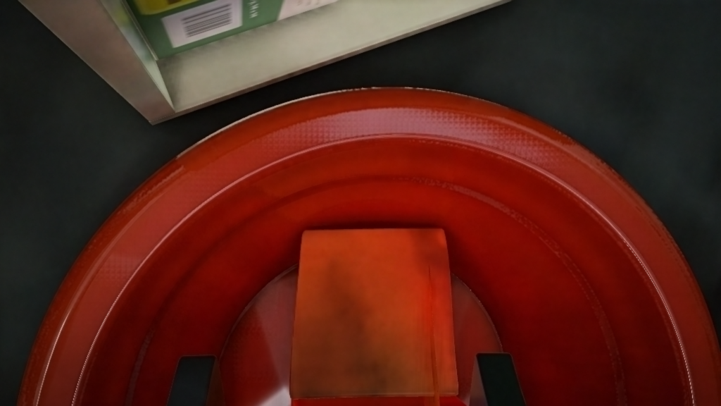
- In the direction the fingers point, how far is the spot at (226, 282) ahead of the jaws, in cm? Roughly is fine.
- 4 centimetres.
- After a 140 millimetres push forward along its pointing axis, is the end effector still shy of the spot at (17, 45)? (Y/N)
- N.
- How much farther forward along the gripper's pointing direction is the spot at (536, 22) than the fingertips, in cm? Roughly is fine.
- 12 centimetres ahead.
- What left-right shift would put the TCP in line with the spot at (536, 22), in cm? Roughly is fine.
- 6 centimetres to the right, more or less.
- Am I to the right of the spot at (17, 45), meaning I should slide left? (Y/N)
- Y.
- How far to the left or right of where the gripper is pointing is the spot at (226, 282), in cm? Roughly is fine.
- From here, 3 centimetres to the left.
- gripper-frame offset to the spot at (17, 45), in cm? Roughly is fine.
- The gripper should go 10 centimetres to the left, 5 centimetres up and 8 centimetres forward.
